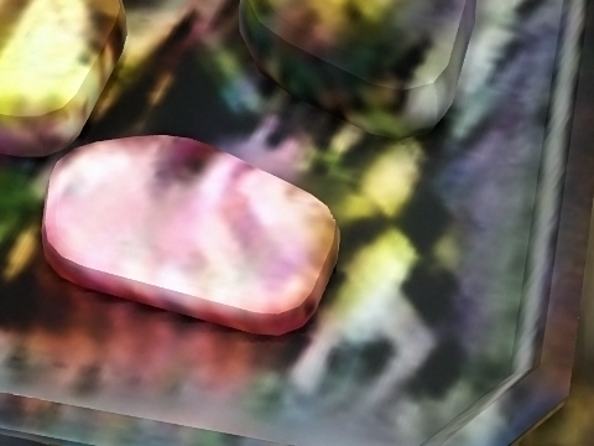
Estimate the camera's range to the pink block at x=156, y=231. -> roughly 90.3 centimeters
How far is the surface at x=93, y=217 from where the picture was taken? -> roughly 90.8 centimeters
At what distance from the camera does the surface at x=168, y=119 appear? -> roughly 96.3 centimeters
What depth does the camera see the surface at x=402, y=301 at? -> roughly 89.6 centimeters
